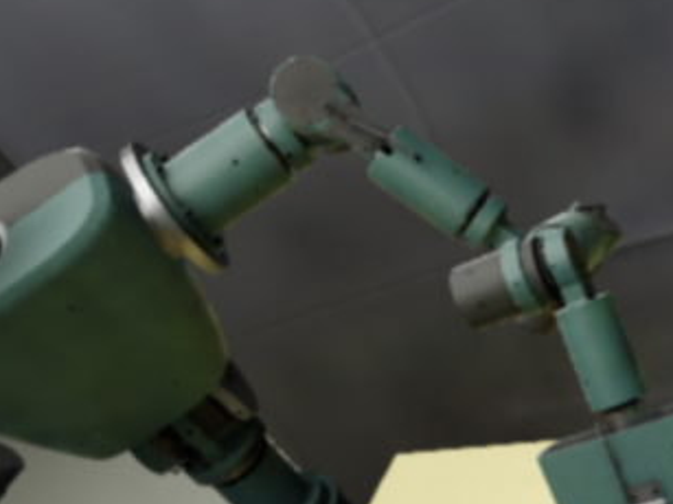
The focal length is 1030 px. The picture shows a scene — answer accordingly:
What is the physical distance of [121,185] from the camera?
1182 millimetres

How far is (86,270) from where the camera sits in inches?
44.62

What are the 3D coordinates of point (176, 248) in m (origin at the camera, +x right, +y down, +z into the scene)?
(-0.172, 0.000, 1.206)

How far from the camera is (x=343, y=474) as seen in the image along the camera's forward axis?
2.118 m

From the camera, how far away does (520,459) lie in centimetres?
120.1

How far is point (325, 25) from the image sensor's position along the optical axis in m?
1.519

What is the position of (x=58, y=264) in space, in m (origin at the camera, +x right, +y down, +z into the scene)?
(-0.275, 0.017, 1.118)

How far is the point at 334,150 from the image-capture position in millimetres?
1244

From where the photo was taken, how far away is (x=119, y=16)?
5.286ft

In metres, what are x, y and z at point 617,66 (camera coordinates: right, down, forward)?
(0.379, -0.250, 1.396)

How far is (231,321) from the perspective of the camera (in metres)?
1.941

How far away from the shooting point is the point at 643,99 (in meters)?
1.411
